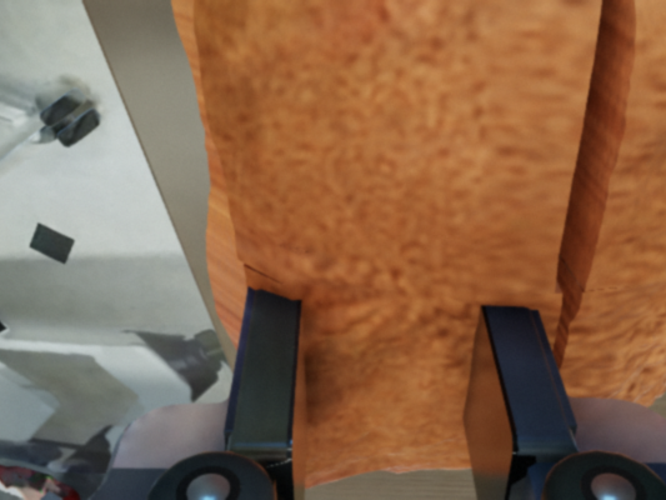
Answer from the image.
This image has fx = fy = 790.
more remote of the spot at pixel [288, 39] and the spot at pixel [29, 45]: The spot at pixel [29, 45]
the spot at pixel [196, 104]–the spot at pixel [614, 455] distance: 15 centimetres
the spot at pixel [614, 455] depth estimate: 8 centimetres
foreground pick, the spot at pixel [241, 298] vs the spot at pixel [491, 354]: The spot at pixel [491, 354]
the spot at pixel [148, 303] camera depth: 120 centimetres
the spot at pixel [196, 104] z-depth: 20 centimetres
